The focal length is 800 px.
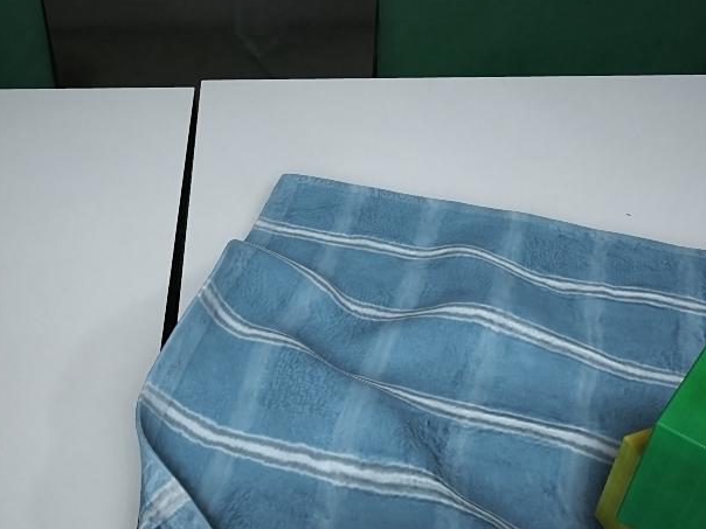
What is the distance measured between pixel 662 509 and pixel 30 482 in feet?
0.80

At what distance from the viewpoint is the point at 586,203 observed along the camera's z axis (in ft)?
1.66

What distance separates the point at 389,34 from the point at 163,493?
80.8 cm

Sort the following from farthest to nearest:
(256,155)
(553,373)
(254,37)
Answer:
(254,37)
(256,155)
(553,373)

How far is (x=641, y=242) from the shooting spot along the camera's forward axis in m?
0.47

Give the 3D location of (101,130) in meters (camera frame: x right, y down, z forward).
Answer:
(-0.175, -0.093, 0.554)

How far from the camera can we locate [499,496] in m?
0.33

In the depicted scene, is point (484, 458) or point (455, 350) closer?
point (484, 458)

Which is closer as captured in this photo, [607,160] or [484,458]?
[484,458]

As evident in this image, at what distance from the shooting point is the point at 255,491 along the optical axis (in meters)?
0.33

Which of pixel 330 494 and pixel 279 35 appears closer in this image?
pixel 330 494

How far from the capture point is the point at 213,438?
13.51 inches

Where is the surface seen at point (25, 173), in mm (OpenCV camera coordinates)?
(-209, -58, 508)

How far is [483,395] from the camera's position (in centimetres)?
37.2

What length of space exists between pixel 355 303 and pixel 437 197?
0.12 meters

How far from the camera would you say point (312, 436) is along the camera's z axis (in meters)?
0.34

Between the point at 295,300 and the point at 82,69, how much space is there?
114.5 cm

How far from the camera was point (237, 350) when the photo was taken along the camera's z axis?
370mm

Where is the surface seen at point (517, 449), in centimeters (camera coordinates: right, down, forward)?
(7.0, 7.9, 34.4)

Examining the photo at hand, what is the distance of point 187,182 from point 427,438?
0.891 feet

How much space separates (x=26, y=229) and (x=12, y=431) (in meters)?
0.15

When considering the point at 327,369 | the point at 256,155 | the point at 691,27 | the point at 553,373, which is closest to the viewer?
the point at 327,369

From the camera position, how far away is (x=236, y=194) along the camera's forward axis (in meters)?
0.50
